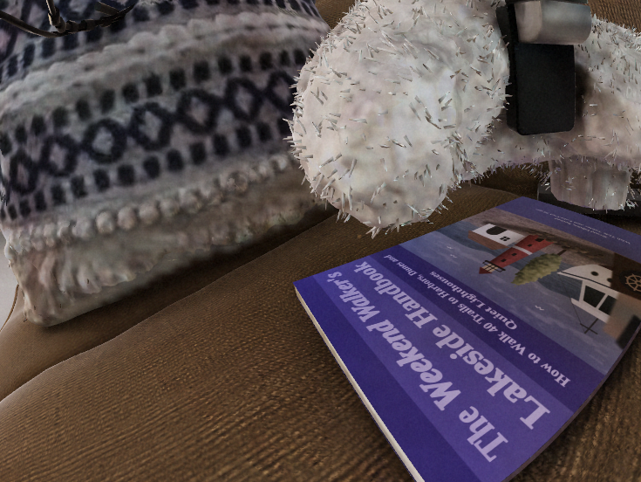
I want the one farther from the camera, the purple book at [521, 288] or the white plush toy at [413, 110].
Answer: the purple book
I want the one farther from the camera, pixel [573, 279] or pixel [23, 148].
Answer: pixel [23, 148]
I want the one farther from the camera, pixel [612, 236] or pixel [153, 270].
Answer: pixel [153, 270]
I want the one farther from the camera, pixel [239, 262] or pixel [383, 468].
Answer: pixel [239, 262]
Distance of pixel [526, 174] from the lens?
Answer: 27.0 cm
How far off is the white plush toy at [413, 110] from the purple book at [521, 288]?
Answer: 13.1 cm
Between pixel [526, 174] and pixel [239, 262], what's the distance?
Answer: 30.9 cm
